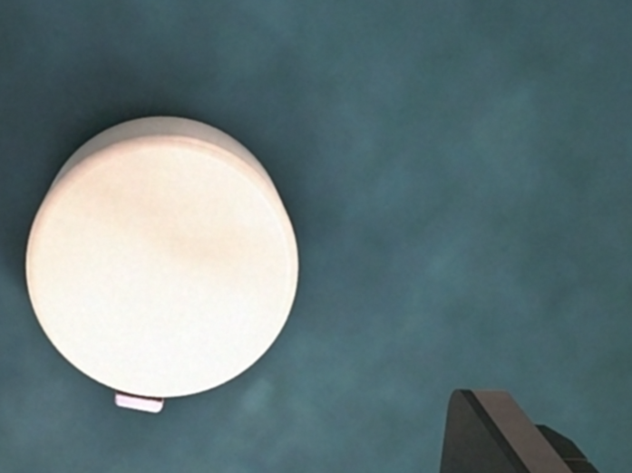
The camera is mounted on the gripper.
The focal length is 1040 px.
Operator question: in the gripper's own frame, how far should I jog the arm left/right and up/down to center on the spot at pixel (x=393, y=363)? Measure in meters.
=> 0.056 right, then 0.023 down
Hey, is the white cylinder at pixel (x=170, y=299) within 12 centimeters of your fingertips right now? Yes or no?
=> yes
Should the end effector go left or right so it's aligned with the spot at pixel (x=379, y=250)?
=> right
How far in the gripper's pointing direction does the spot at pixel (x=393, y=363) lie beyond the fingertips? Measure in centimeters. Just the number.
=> 8.3
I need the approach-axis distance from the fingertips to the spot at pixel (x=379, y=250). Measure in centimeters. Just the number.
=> 8.3
